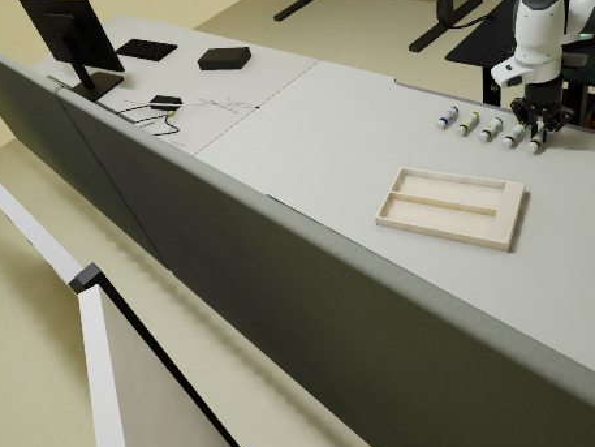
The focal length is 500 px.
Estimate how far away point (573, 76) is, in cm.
124.7
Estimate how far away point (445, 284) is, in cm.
100.1
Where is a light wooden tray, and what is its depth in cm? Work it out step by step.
Pixel: (492, 223)
Edges: (388, 191), (516, 218)
Size in pixels = √((516 - 388)² + (218 - 191)²) = 131 px
Real size ≈ 27.8 cm
Distance from the camera = focal length · real size / size in pixels = 500 · 27.8 / 131 = 106.1 cm
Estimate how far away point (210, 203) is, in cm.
87.4
